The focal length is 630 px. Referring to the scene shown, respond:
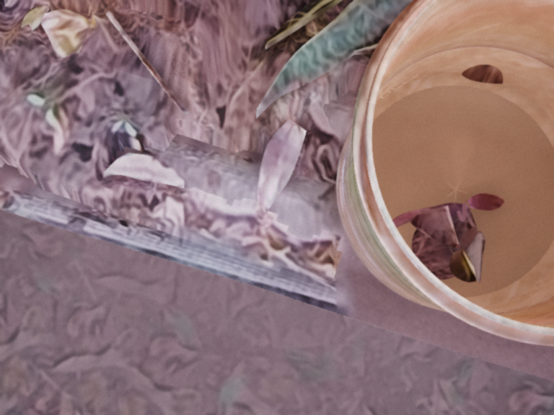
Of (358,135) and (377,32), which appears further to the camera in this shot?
(377,32)

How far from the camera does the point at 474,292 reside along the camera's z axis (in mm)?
460

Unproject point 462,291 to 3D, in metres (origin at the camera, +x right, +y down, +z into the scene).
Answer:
(0.134, 0.061, 0.461)

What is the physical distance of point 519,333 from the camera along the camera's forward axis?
284 mm

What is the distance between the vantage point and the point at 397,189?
1.539 feet

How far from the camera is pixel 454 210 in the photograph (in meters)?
0.45

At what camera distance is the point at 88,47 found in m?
0.46

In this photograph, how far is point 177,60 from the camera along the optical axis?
1.474 ft

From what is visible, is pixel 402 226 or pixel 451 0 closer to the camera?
pixel 451 0

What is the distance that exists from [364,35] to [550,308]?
9.07 inches

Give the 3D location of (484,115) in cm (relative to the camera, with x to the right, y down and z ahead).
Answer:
(15.5, -6.9, 47.3)

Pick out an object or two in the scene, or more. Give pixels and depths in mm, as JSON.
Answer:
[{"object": "dried cream leaf", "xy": [66, 32], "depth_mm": 465}, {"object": "dry twig", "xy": [161, 81], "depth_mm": 460}, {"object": "pale purple leaf", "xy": [278, 161], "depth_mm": 473}, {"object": "narrow snake plant leaf", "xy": [304, 15], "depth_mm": 454}]

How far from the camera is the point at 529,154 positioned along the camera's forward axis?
47.0 cm

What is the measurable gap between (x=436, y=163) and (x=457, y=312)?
205 mm

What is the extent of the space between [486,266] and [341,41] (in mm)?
196

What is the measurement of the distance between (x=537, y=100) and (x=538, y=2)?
13.2 centimetres

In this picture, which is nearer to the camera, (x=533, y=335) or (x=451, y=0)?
(x=533, y=335)

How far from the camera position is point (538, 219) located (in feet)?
1.52
